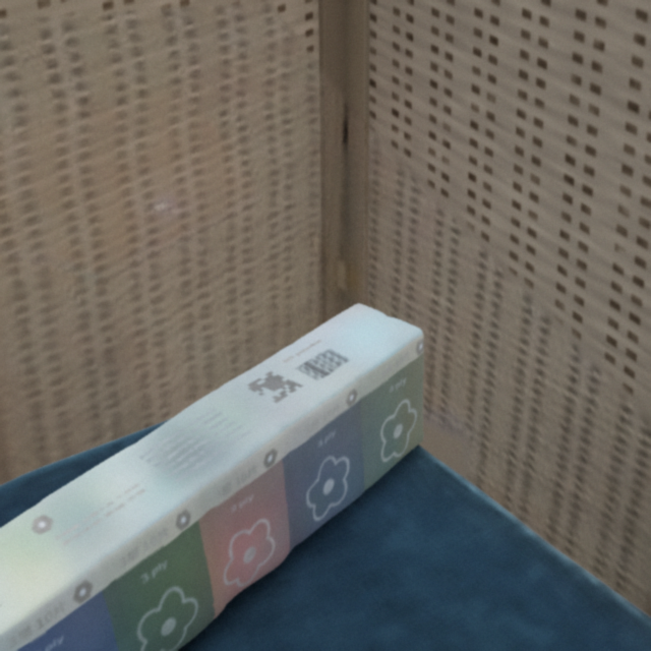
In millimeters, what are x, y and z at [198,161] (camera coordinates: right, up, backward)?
(-116, 151, -1045)

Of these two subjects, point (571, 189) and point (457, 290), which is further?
point (457, 290)

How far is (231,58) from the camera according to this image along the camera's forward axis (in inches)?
40.72

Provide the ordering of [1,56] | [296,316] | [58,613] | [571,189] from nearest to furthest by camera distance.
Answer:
[58,613] < [1,56] < [571,189] < [296,316]

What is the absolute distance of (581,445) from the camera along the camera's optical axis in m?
1.005

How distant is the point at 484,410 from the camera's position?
44.44 inches

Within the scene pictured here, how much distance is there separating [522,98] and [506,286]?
0.592 feet

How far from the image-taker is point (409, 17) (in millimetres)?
1047

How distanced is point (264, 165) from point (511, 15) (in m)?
0.307

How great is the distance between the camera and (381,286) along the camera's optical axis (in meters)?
1.238

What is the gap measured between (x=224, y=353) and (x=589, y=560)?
0.414 m

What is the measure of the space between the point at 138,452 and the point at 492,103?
0.579m

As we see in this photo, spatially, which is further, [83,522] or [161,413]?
[161,413]

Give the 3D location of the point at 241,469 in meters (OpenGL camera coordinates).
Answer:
(-0.037, -0.063, -0.499)

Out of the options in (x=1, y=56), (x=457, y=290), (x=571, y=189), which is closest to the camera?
(x=1, y=56)

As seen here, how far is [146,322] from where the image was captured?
1.063 m

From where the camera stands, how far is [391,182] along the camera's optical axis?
3.803ft

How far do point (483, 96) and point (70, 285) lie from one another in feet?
1.275

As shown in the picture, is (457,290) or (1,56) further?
(457,290)

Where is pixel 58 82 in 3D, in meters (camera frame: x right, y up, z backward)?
(-0.207, 0.189, -0.886)

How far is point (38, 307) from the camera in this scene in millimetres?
948

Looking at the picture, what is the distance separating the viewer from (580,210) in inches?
35.91

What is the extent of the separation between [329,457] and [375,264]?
27.41 inches
